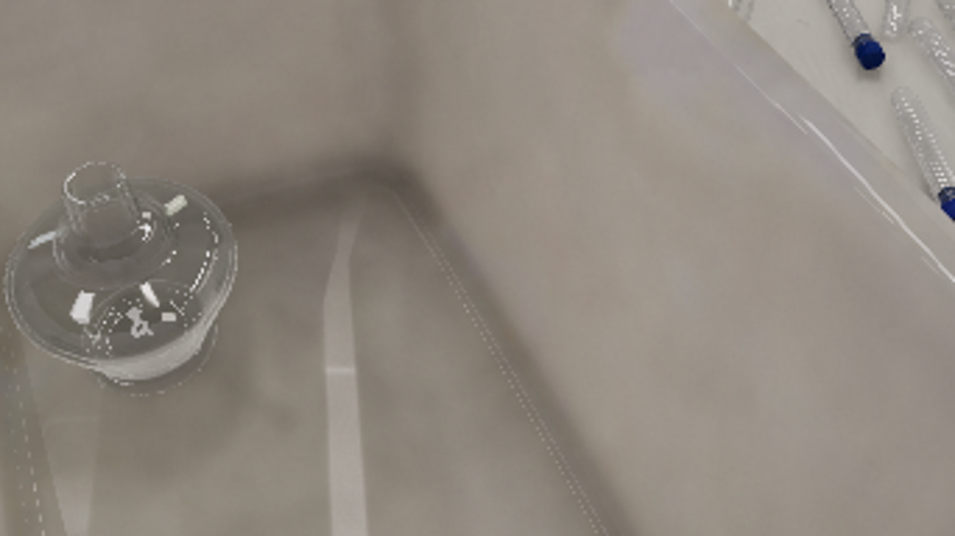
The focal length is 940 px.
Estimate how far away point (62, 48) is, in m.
0.333
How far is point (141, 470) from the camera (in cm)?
32.7
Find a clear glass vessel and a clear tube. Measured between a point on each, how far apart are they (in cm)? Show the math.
Clear glass vessel: pixel (129, 252), depth ≈ 30.4 cm
Clear tube: pixel (903, 96), depth ≈ 46.5 cm
Difference in the image plane ≈ 33.3 cm
Depth difference = 46.5 − 30.4 = 16.1 cm
Total distance = √(difference in the image plane² + depth difference²) = √(33.3² + 16.1²) = 37.0 cm
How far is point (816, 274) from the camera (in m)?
0.201
